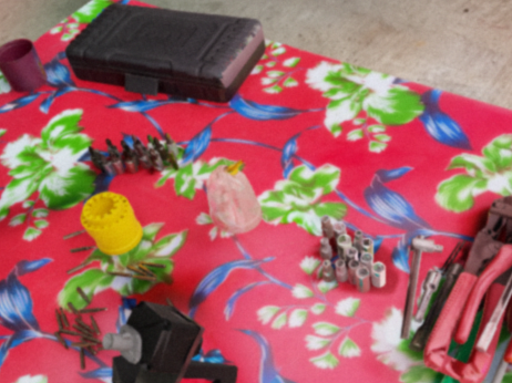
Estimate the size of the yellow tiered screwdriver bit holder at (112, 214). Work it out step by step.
Real size ≈ 6.5 cm
Edges: (96, 194), (126, 252)
Apparent size = sqrt((126 - 96)^2 + (252 - 194)^2) = 65 px
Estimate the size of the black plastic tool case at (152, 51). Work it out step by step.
Real size ≈ 25.6 cm
Edges: (69, 42), (256, 63)
Apparent size = sqrt((256 - 69)^2 + (63 - 42)^2) = 188 px
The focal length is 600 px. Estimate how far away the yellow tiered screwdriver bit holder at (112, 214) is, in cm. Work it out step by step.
Depth = focal length * real size / apparent size = 600 * 6.5 / 65 = 60.0 cm
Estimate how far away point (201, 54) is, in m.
0.742
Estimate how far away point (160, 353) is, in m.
0.265
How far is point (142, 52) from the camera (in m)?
0.762
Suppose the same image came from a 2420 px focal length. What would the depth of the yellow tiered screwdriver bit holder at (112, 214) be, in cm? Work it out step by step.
Depth = focal length * real size / apparent size = 2420 * 6.5 / 65 = 242.0 cm
